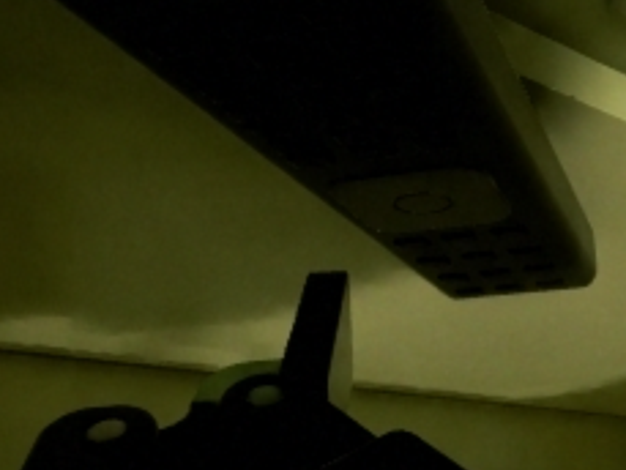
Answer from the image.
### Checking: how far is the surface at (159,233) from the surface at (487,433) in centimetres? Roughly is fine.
44 cm

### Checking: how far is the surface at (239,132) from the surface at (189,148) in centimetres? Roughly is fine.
7 cm

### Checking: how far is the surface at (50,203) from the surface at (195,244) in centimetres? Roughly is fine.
5 cm

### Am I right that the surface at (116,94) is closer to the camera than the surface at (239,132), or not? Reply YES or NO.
NO

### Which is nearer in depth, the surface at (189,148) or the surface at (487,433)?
The surface at (189,148)

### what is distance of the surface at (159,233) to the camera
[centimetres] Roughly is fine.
29 cm

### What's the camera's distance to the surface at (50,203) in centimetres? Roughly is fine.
27 cm

